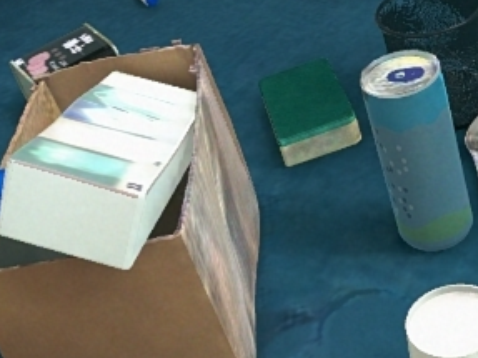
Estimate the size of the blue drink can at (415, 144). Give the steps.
Physical size ≈ 14.4 cm
Edges: (395, 51), (439, 249)
Apparent size = √((439 − 395)² + (249 − 51)²) = 203 px
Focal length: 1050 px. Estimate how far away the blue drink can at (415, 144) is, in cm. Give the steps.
Distance from the camera = focal length × physical size / apparent size = 1050 × 14.4 / 203 = 74.5 cm
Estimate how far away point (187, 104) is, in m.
0.741
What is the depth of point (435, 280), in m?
0.721
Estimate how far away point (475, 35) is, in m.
0.823
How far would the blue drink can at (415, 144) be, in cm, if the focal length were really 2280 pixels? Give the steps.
Distance from the camera = focal length × physical size / apparent size = 2280 × 14.4 / 203 = 161.7 cm
